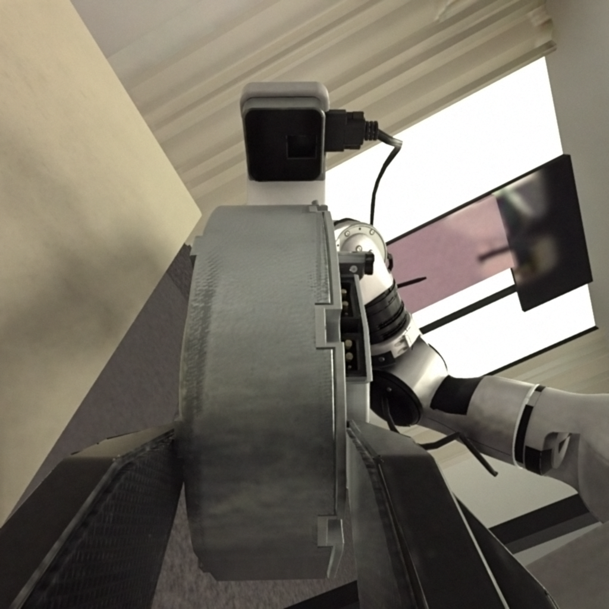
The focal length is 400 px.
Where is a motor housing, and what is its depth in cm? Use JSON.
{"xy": [262, 438], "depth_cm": 6.6}
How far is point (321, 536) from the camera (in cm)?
7.1
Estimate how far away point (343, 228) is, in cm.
31.5
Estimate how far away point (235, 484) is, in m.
0.07
